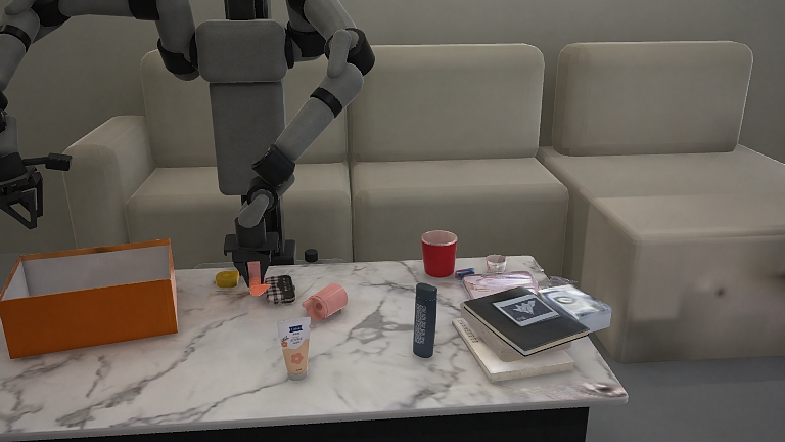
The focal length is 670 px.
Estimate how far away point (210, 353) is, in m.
1.18
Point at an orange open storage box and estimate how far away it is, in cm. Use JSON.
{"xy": [37, 300], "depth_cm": 114.2}
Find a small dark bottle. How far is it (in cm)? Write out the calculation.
Location: (421, 346)
Edge pixels: (423, 357), (427, 283)
Apparent size = √((427 - 423)² + (357 - 283)²) = 74 px
Physical size ≈ 13.3 cm
Distance = focal length × physical size / apparent size = 670 × 13.3 / 74 = 120.4 cm
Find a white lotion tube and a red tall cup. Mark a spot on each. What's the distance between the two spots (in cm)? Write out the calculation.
White lotion tube: pixel (295, 332), depth ≈ 108.1 cm
Red tall cup: pixel (441, 260), depth ≈ 143.5 cm
Gap across the image ≈ 27.8 cm
Depth gap = 143.5 - 108.1 = 35.4 cm
Distance = √(gap across the image² + depth gap²) = √(27.8² + 35.4²) = 45.0 cm
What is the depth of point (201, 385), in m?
1.09
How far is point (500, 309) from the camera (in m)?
1.21
